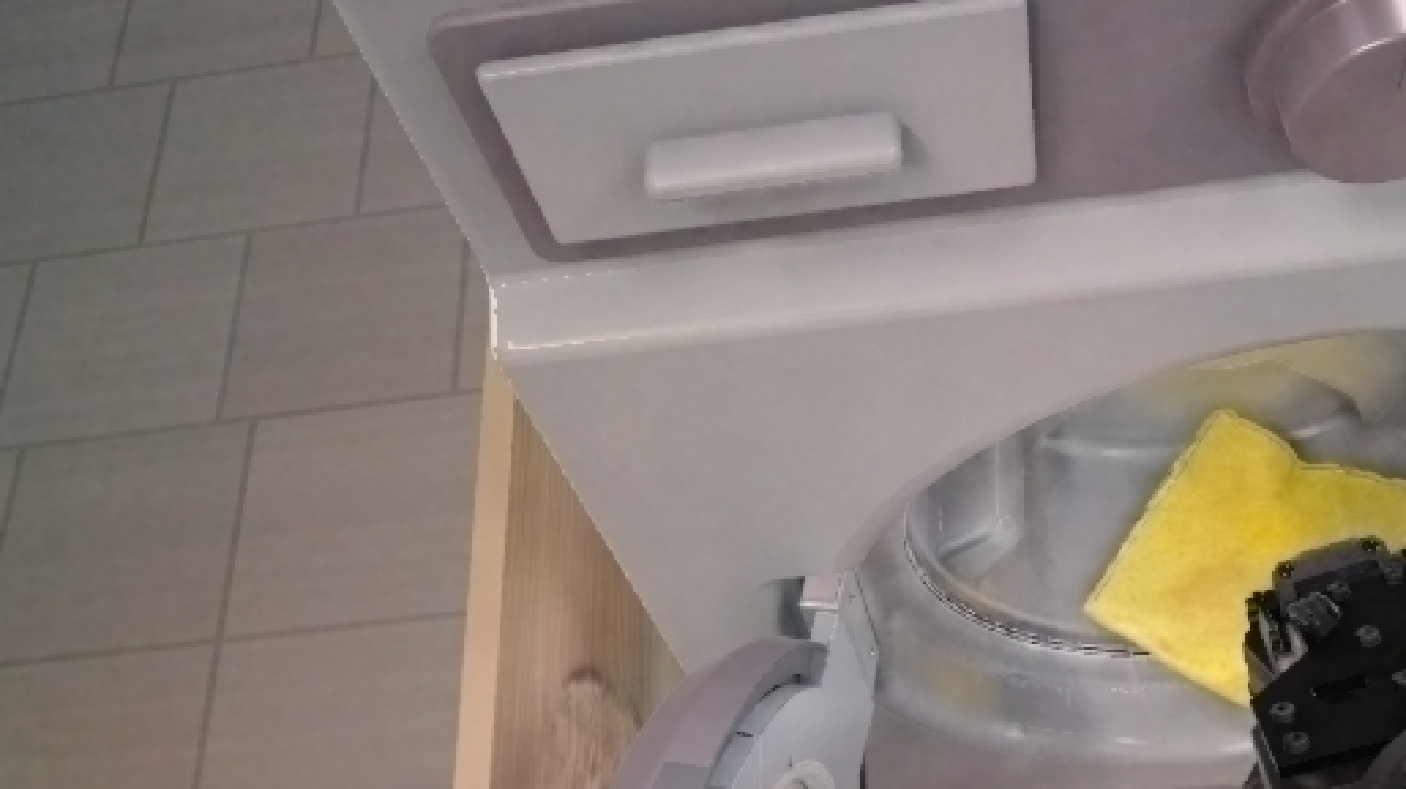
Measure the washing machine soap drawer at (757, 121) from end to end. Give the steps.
True span ≈ 10.0 cm
Edge pixels: (513, 154), (1031, 85)
Apparent span = √((1031 - 513)² + (154 - 85)²) = 523 px
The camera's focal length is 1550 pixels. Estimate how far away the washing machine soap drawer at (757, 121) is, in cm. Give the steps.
Distance from the camera = focal length · true span / apparent span = 1550 · 10.0 / 523 = 29.6 cm
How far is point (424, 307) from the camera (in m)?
1.979
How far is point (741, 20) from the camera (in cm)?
27.9
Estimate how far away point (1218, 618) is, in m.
0.572
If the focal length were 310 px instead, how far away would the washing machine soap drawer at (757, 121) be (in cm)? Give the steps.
Distance from the camera = focal length · true span / apparent span = 310 · 10.0 / 523 = 5.9 cm
